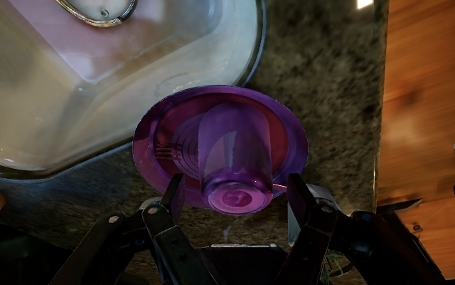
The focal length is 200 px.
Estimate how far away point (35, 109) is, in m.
0.334
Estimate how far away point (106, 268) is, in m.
0.099
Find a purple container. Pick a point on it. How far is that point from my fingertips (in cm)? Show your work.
Where the fingertips would meet: pixel (235, 177), depth ≈ 16.3 cm
Purple container: pixel (247, 189), depth ≈ 14.3 cm
Forward = object depth - fingertip depth = 14.3 - 16.3 = -2.0 cm
Right of the fingertips ≈ 0.8 cm
Down from the fingertips ≈ 0.6 cm
Distance = sqrt(forward^2 + right^2 + down^2) = sqrt((-2.0)^2 + 0.8^2 + 0.6^2) = 2.2 cm
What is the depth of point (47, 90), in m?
0.357
